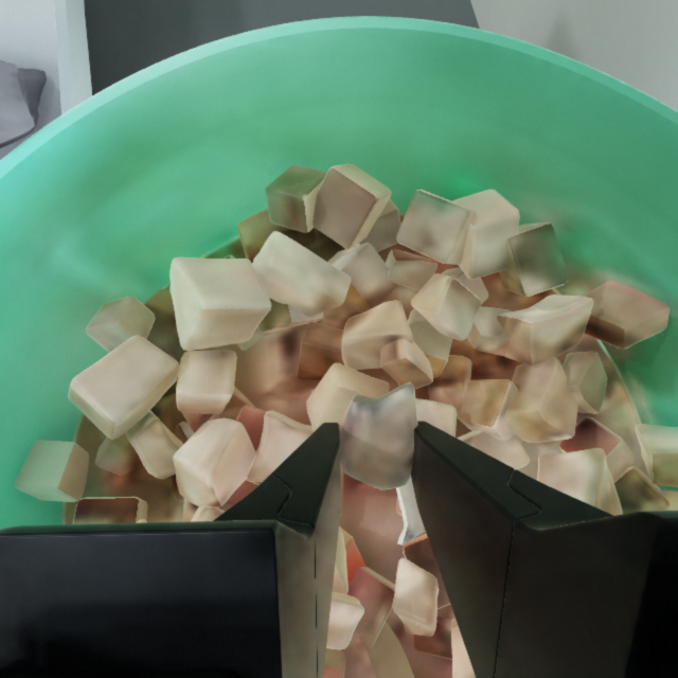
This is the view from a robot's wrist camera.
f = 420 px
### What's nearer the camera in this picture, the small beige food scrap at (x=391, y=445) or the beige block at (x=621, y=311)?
The small beige food scrap.

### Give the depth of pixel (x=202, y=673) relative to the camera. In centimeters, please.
3.8 cm.

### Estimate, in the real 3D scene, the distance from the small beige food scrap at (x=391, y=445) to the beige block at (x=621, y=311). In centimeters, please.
12.7 cm.

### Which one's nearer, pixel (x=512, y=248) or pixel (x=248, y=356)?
Pixel (x=512, y=248).

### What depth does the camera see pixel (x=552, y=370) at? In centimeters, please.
15.8 cm.

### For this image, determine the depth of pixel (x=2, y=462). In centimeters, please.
14.5 cm.

